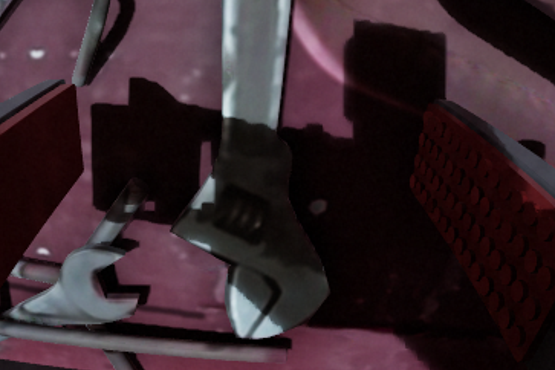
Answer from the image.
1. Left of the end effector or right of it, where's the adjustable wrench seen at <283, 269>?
right
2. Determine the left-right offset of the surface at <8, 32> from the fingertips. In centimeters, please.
left by 7.7 cm
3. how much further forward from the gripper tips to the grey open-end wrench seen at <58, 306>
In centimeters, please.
about 1.1 cm
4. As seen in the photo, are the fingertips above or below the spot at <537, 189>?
above
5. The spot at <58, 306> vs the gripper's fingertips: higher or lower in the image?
lower
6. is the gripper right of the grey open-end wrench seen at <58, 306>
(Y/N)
Y
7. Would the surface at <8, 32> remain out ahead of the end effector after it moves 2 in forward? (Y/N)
N
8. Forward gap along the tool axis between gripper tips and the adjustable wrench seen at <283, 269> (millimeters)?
about 16 mm
